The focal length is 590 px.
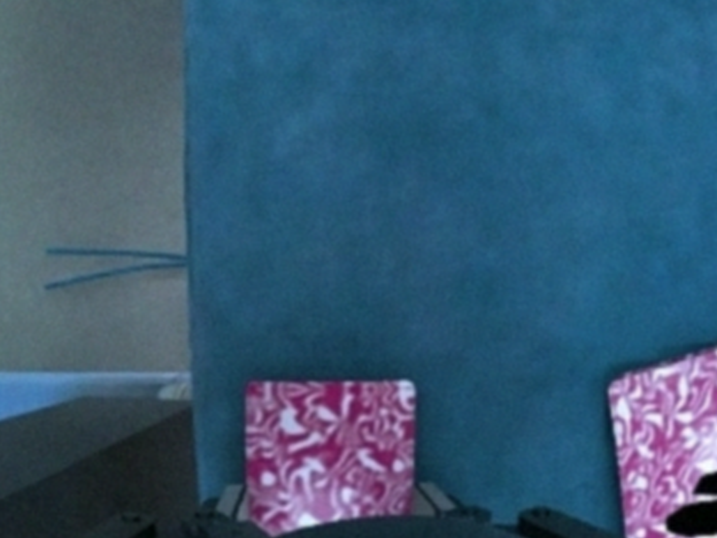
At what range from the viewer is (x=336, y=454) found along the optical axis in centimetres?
18.0

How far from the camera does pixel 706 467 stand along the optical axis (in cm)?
18.4

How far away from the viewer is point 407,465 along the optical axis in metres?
0.186

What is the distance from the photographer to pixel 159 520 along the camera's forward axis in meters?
0.445

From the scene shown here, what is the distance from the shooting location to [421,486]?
180 millimetres

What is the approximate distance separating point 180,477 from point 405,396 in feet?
1.293

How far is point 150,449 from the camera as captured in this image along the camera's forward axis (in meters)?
0.439

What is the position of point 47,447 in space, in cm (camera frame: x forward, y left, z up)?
(34.9, 21.0, -11.9)

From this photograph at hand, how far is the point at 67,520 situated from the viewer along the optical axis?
297 mm

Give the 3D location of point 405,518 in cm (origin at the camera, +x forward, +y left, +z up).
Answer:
(6.2, -0.6, -2.8)

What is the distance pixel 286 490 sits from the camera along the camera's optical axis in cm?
17.7

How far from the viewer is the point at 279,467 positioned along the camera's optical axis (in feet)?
0.587

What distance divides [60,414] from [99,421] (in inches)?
2.18

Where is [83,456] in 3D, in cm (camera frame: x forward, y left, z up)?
(33.2, 17.3, -11.7)
